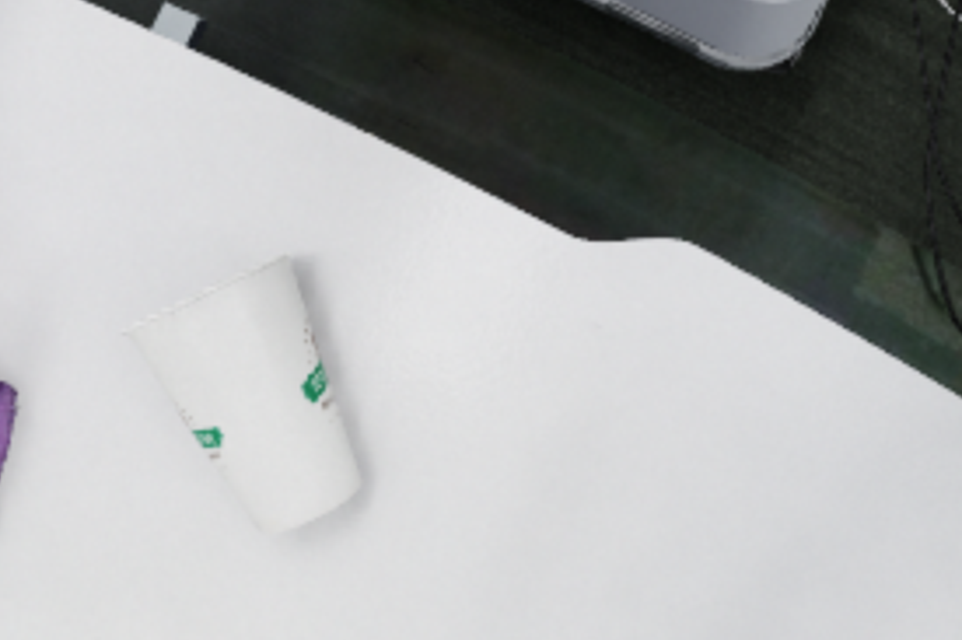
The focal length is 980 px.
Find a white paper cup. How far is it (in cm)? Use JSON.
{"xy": [243, 361], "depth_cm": 42.9}
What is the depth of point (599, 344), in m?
0.462
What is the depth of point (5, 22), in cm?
52.6
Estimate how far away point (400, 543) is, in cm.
49.4
